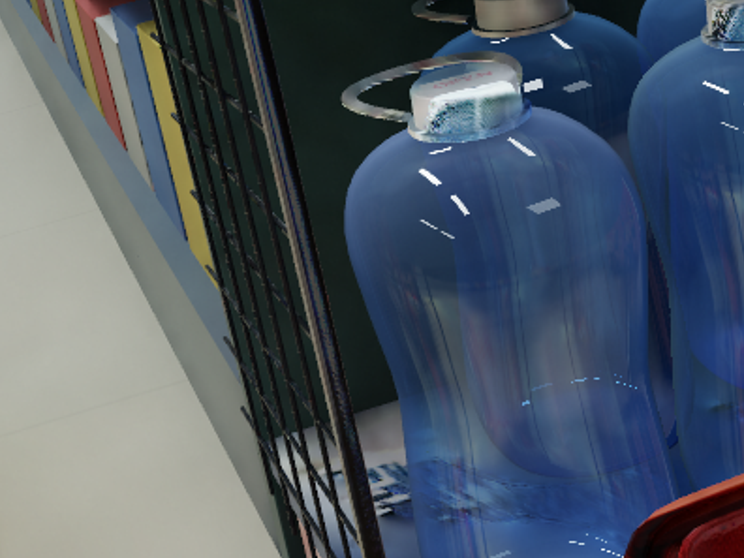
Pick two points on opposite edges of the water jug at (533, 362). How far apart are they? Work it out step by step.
True span ≈ 11.5 cm
Edges: (398, 395), (647, 336)
Span in pixels = sqrt((647 - 398)^2 + (395 - 336)^2) = 256 px
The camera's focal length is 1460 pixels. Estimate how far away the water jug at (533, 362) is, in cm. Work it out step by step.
Depth = focal length * true span / span in pixels = 1460 * 11.5 / 256 = 65.6 cm
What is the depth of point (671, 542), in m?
0.576
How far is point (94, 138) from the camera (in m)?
1.712
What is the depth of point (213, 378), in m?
1.201
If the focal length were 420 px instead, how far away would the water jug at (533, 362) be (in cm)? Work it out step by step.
Depth = focal length * true span / span in pixels = 420 * 11.5 / 256 = 18.9 cm
